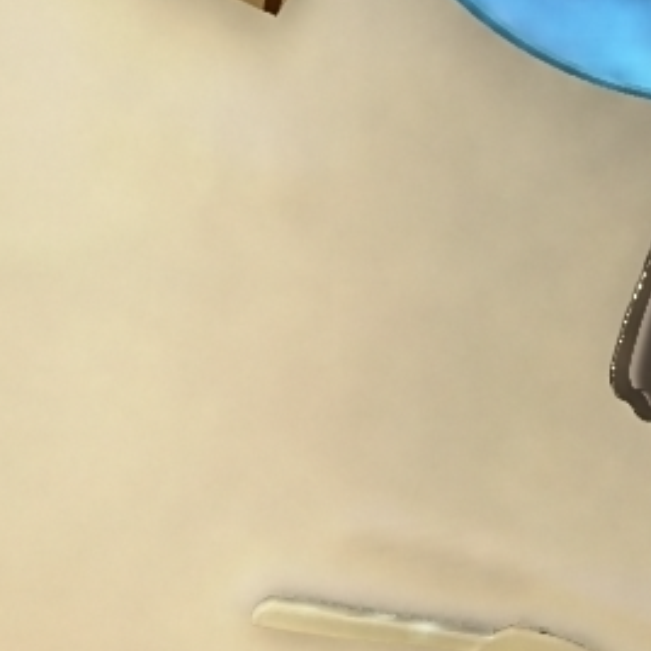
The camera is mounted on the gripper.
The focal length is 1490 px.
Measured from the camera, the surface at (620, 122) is 321 millimetres away.
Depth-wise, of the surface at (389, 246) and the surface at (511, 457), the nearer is the surface at (389, 246).
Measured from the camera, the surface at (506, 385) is 375 millimetres away.
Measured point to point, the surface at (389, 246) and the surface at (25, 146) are 85 millimetres apart.
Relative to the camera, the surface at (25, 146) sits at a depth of 290 millimetres.
